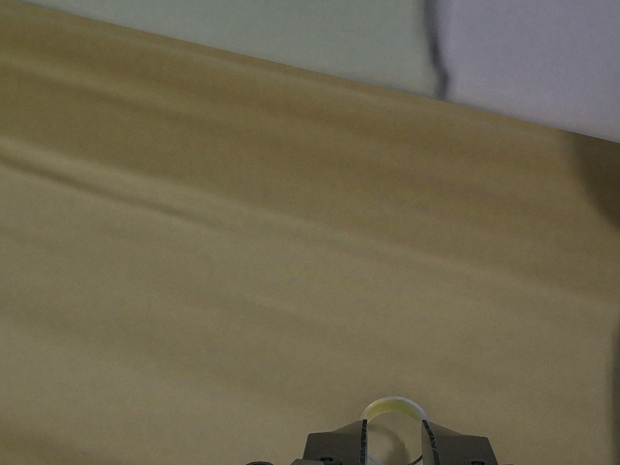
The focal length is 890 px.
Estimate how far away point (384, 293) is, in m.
0.29
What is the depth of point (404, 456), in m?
0.26
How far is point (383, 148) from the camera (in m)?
0.31
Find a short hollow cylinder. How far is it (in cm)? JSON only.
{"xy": [416, 413], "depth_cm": 24.0}
